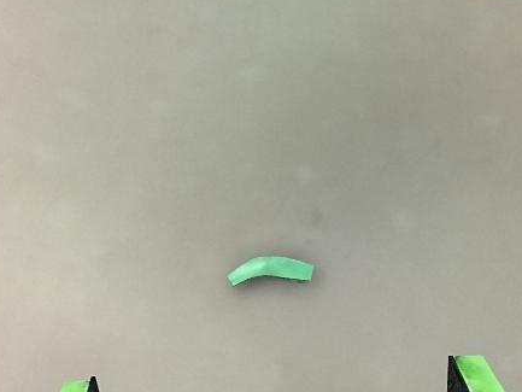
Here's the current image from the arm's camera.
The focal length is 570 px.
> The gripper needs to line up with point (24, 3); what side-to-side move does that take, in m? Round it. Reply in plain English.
Close to 0.14 metres left.
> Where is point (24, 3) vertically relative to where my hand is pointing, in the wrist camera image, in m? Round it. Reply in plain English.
It's 0.09 metres up.
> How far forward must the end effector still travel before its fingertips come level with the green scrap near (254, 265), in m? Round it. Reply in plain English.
0.10 metres in the pointing direction.
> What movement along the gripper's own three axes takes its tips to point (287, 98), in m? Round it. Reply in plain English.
Go 0.01 metres right, 0.04 metres up and 0.17 metres forward.
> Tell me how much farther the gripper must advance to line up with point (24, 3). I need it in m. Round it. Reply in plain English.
Close to 0.23 metres.
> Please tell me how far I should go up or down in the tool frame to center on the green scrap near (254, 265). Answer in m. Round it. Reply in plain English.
The up/down move of the end effector in its own frame that lines it up with the green scrap near (254, 265) is 0.02 metres down.
